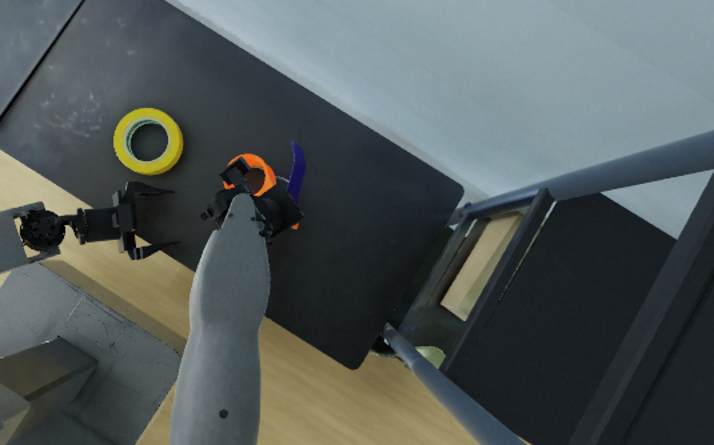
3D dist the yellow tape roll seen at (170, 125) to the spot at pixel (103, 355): 76 cm
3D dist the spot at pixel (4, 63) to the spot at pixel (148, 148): 31 cm
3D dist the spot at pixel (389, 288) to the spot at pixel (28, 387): 72 cm
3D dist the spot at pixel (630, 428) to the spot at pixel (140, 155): 99 cm
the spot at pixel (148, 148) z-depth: 121 cm
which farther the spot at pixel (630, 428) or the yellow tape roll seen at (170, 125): The yellow tape roll seen at (170, 125)
